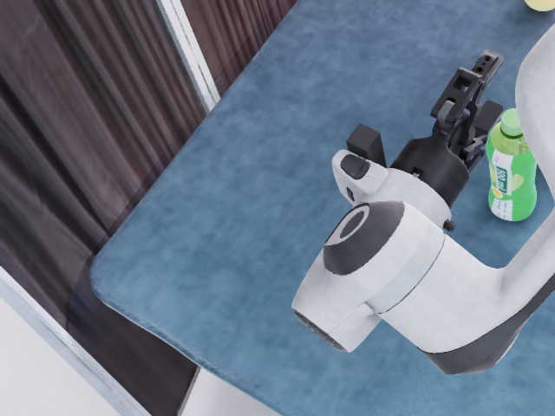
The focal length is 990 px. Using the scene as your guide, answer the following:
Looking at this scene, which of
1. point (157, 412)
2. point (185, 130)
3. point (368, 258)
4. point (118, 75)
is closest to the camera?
point (368, 258)

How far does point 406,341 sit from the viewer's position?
1308 mm

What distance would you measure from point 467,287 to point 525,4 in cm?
80.3

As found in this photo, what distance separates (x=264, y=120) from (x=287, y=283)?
280 millimetres

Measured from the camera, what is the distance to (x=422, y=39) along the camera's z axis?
154.0 cm

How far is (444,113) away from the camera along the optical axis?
0.971 m

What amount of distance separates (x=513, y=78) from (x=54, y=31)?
2.187 feet

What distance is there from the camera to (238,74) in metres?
1.840

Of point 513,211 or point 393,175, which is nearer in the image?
point 393,175

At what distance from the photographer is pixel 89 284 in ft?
5.001

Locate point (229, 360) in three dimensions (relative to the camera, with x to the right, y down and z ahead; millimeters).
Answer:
(-65, 207, 1344)

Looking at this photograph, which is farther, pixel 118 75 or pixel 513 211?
pixel 118 75

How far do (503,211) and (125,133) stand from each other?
22.82 inches

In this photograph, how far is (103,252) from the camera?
1.466 meters

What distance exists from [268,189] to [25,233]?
13.99 inches

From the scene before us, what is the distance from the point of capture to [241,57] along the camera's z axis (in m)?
1.826

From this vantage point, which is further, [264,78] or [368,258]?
[264,78]

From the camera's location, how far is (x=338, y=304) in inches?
35.55

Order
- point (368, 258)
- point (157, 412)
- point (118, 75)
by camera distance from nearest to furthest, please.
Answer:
point (368, 258) < point (118, 75) < point (157, 412)

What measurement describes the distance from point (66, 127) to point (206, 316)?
0.325 metres

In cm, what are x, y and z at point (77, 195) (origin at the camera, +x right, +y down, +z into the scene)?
(-28.8, -1.8, 143.3)

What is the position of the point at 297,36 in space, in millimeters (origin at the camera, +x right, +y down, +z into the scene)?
(33, -274, 1591)

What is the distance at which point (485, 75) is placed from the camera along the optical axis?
1.002 metres
